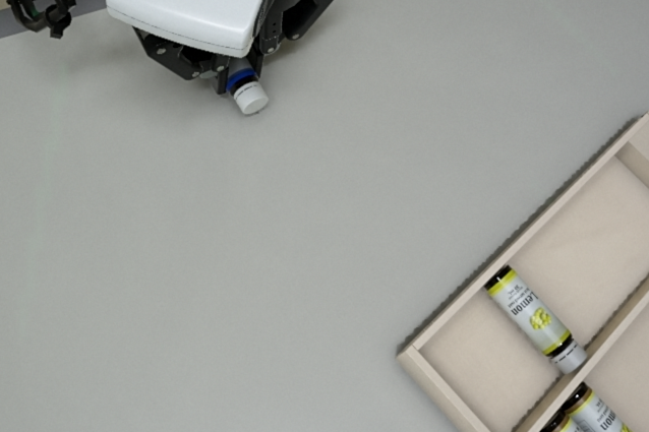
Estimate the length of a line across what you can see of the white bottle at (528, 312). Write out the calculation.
Real size ≈ 2.3 cm
Edge pixels: (516, 324), (542, 300)
Size in the image = √((542 - 516)² + (324 - 300)²) = 35 px
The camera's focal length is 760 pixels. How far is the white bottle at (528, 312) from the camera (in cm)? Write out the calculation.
Depth = focal length · real size / size in the image = 760 · 2.3 / 35 = 49.9 cm
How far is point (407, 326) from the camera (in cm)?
50.4
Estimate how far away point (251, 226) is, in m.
0.51
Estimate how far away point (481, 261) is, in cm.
53.4
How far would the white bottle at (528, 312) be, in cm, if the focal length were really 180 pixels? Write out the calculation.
Depth = focal length · real size / size in the image = 180 · 2.3 / 35 = 11.8 cm
